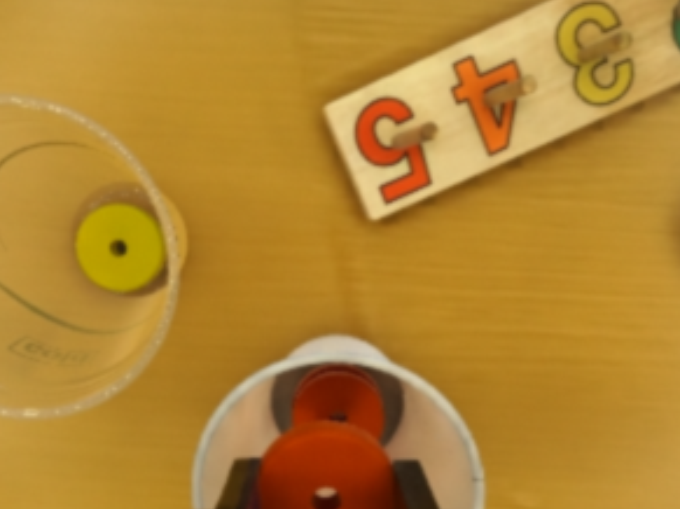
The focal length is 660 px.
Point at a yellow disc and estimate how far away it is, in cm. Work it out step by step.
Position in the image: (136, 229)
Edge pixels: (121, 203), (121, 291)
Span in pixels = 291 - 203 = 88 px
Actual span ≈ 3.8 cm
Distance from the camera = focal length · actual span / span in pixels = 660 · 3.8 / 88 = 28.5 cm
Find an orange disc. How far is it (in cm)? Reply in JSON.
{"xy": [361, 498], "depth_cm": 16.9}
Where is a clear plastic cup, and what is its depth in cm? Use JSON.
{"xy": [50, 337], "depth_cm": 24.5}
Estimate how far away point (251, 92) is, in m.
0.29
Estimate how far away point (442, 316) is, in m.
0.30
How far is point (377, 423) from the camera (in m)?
0.27
